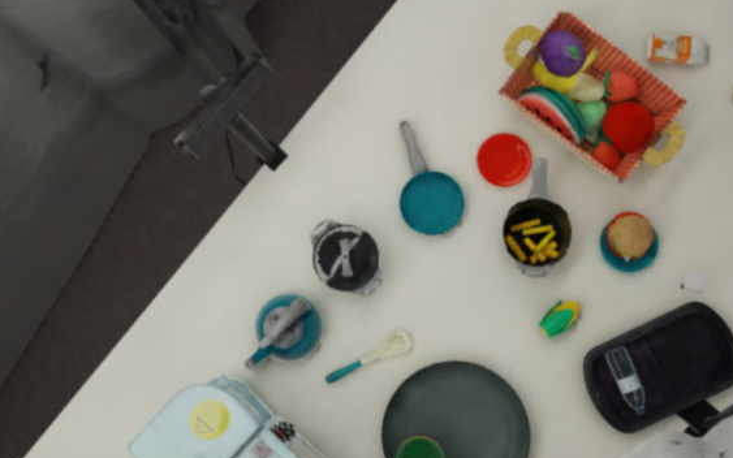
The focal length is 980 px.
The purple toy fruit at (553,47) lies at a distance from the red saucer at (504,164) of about 0.7 ft.
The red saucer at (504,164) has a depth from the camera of 5.7 ft.
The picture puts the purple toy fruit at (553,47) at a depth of 5.4 ft.
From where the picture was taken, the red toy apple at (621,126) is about 5.4 ft away.
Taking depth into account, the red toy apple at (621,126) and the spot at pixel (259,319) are 2.3 ft apart.
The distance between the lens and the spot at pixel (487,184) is 5.7 ft.
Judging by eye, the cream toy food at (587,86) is 5.5 ft from the camera.
